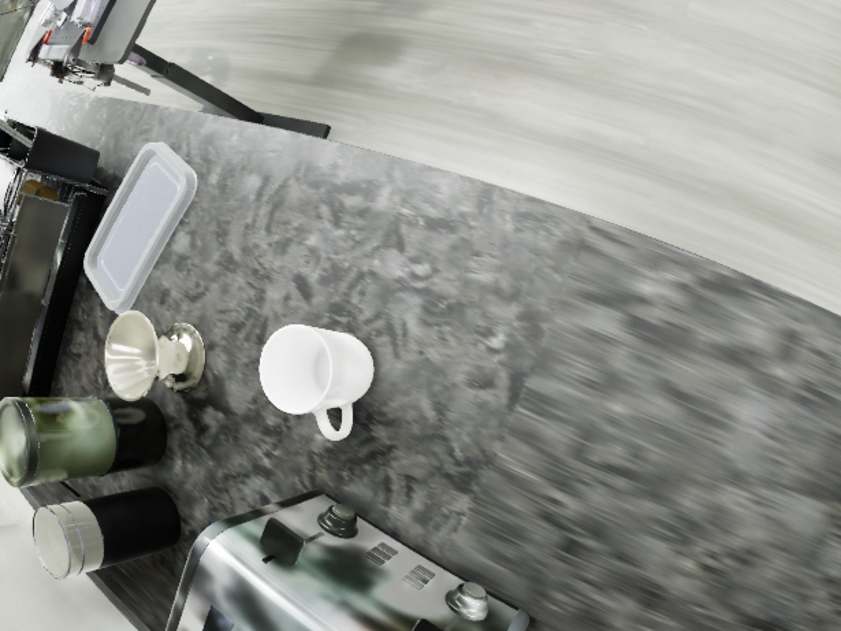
How far does the shiny flared container near (129, 351) lie from the point of view of this shot? I need it in cm. Digits only.
=> 61
Would the mug near (311, 355) go between two walls 5.1cm apart?
=> No.
Who's farther from the camera here, the jar near (103, 524) or the black dish rack near (17, 334)?
=> black dish rack
Let me know the depth of the translucent plastic lid near (162, 200). I need it in cm. Digits only.
=> 70
How far do you reckon the translucent plastic lid near (162, 200) is from the black dish rack near (17, 334)? I need it in cm. Digits only.
=> 31
